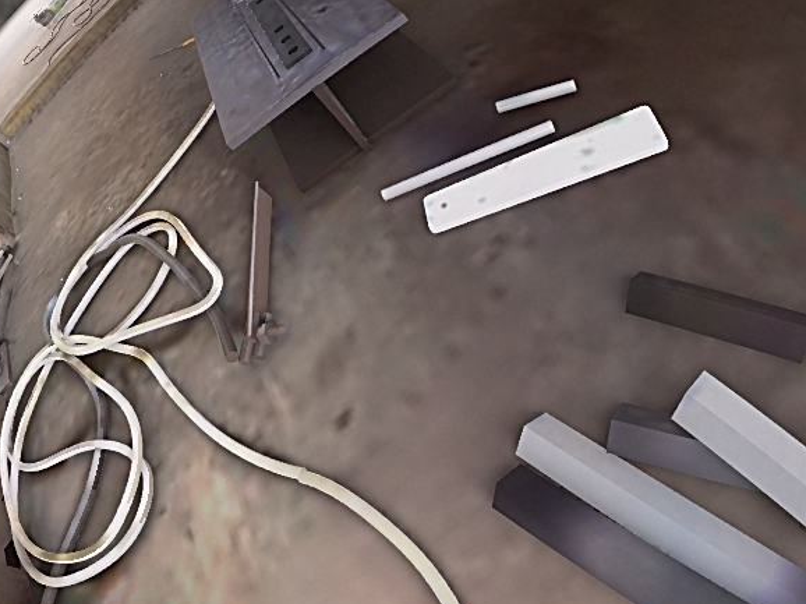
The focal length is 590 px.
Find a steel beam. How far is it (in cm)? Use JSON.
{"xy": [317, 105], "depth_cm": 65.0}
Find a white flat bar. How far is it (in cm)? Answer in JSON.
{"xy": [573, 165], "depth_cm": 41.4}
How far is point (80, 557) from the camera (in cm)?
46.0
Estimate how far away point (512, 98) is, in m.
0.481
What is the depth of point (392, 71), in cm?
60.3
